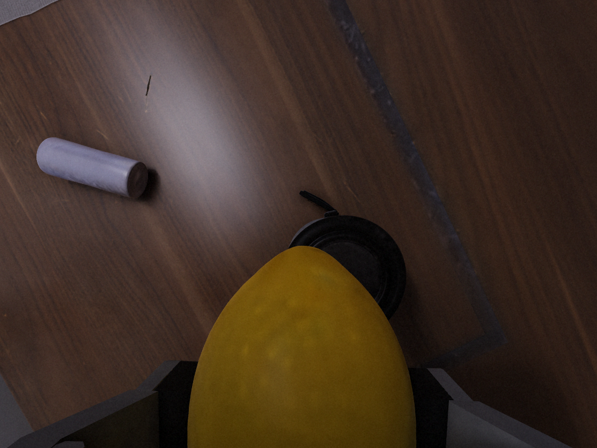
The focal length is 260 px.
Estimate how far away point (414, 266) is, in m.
0.26
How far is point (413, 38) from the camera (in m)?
0.25
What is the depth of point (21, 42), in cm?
25.0
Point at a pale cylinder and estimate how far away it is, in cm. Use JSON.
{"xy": [64, 155], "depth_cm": 22.7}
